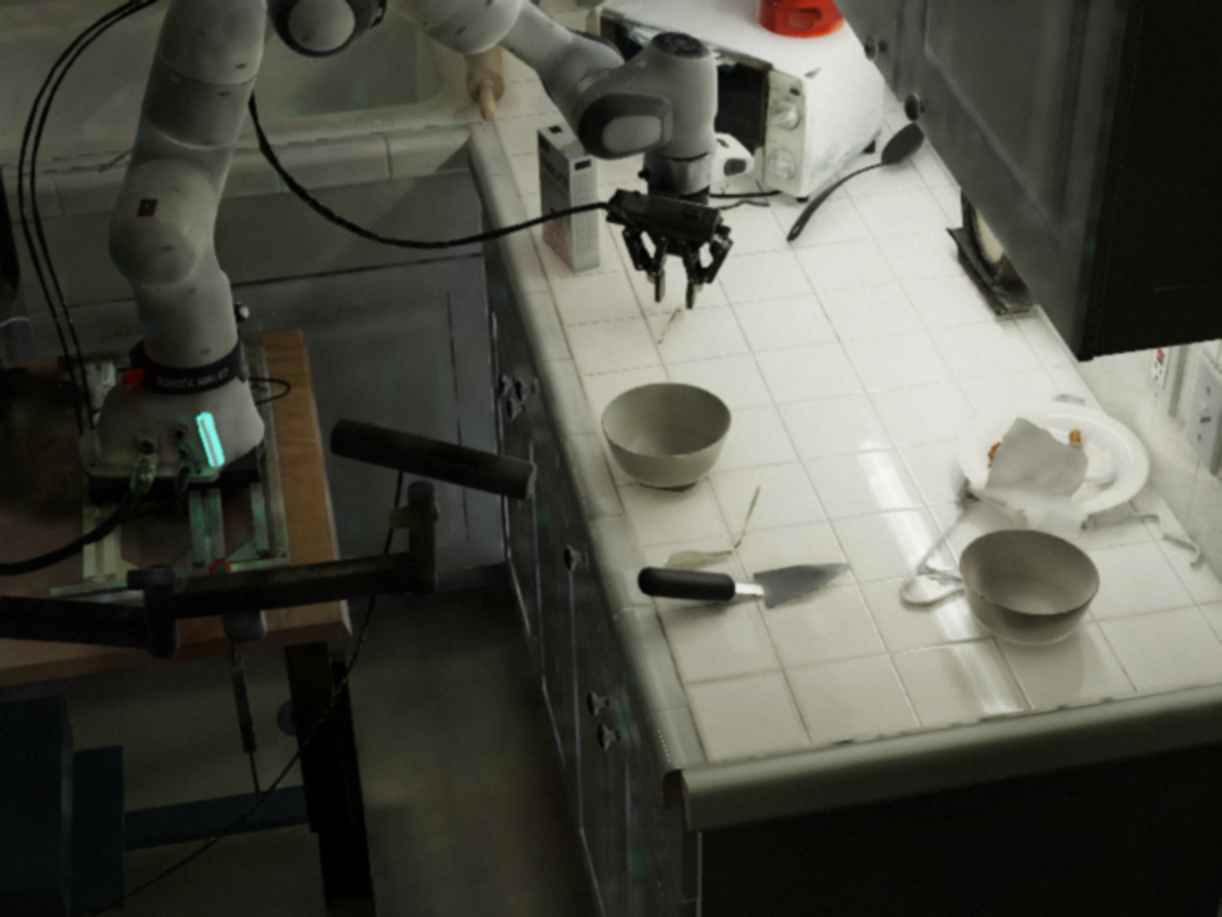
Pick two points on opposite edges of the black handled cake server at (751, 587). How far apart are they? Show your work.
Real size: about 19.6 cm
Edge pixels: (639, 589), (820, 586)
Size in the image = sqrt((820 - 639)^2 + (589 - 586)^2) = 181 px
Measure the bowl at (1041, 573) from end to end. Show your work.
Real size: about 13.7 cm
Edge pixels: (964, 586), (1099, 586)
Size in the image = 1099 - 964 = 135 px
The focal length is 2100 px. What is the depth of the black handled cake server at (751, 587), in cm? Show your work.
Depth = focal length * real size / size in the image = 2100 * 19.6 / 181 = 227.4 cm
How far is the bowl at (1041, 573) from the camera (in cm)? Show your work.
Depth = focal length * real size / size in the image = 2100 * 13.7 / 135 = 213.1 cm
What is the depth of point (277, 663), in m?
3.50
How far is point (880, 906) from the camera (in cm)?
220.1
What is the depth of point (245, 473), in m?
2.53
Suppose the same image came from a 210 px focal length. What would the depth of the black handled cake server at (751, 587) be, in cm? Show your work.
Depth = focal length * real size / size in the image = 210 * 19.6 / 181 = 22.7 cm
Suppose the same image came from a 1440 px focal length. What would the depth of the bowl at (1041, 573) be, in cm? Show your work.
Depth = focal length * real size / size in the image = 1440 * 13.7 / 135 = 146.1 cm
